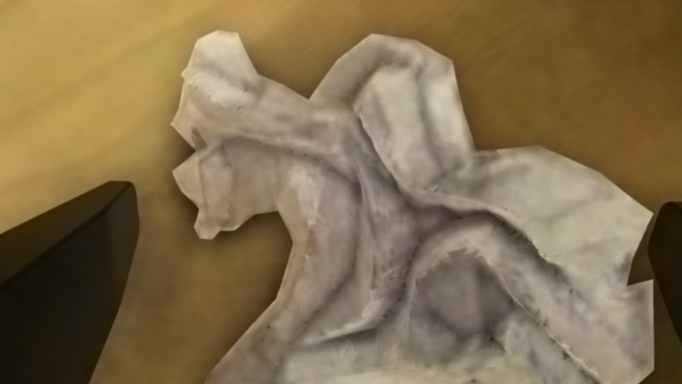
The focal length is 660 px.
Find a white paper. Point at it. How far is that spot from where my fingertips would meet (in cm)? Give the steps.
Where the fingertips would meet: pixel (388, 219), depth ≈ 11.2 cm
White paper: pixel (358, 167), depth ≈ 10.8 cm
Ahead = object depth − fingertip depth = 10.8 − 11.2 = -0.4 cm
Right of the fingertips ≈ -0.6 cm
Down from the fingertips ≈ -0.9 cm
Total distance = √(ahead² + right² + down²) = √((-0.4)² + (-0.6)² + (-0.9)²) = 1.2 cm
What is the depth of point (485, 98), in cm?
14.4
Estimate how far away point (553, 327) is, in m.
0.093
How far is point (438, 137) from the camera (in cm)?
10.4
